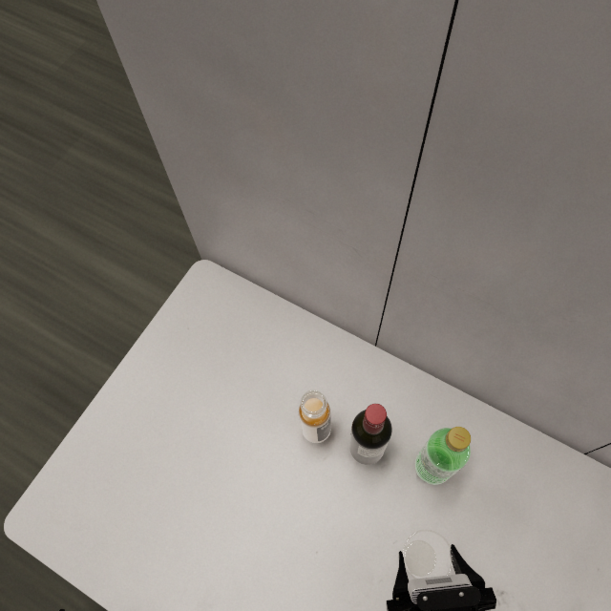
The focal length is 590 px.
1. Range to the dark wine bottle @ (365, 428)?
84.1 centimeters
2. the spot at (308, 156) or the spot at (280, 472) nearer to camera
The spot at (308, 156)
3. Estimate the distance between the camera and the orange juice bottle @ (316, 428).
91.0 centimeters
4. Does the green soda bottle @ (436, 454) fall at a range of less than 30 centimeters from the camera? Reply YES or NO.
NO
5. What is the depth value of the spot at (61, 312)?
198.1 centimeters
6. distance from camera to the spot at (354, 103)?
57.0 centimeters
